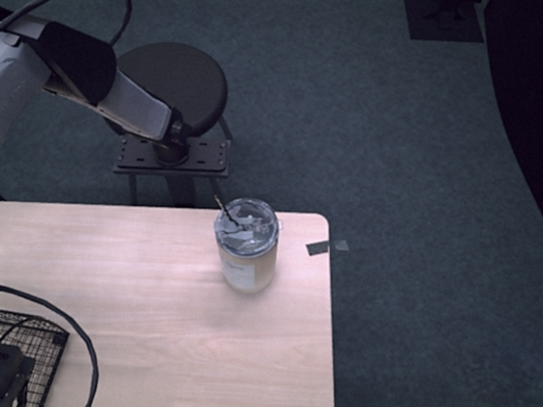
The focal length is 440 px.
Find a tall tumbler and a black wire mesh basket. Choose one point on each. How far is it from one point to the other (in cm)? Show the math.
Tall tumbler: pixel (242, 275), depth ≈ 63.8 cm
Black wire mesh basket: pixel (62, 341), depth ≈ 67.2 cm
Difference across the image ≈ 29.4 cm
Depth difference = 67.2 - 63.8 = 3.4 cm
Total distance = √(difference across the image² + depth difference²) = √(29.4² + 3.4²) = 29.6 cm
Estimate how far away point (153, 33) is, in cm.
186.5
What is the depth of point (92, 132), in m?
1.612
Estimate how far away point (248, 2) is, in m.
1.976
